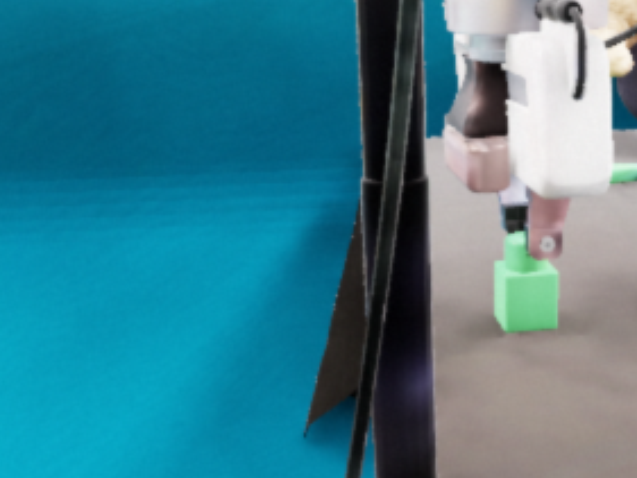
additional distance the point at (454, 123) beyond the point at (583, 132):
0.098m
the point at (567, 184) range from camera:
0.499m
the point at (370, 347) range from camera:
0.256m
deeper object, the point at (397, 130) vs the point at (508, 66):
The point at (508, 66)
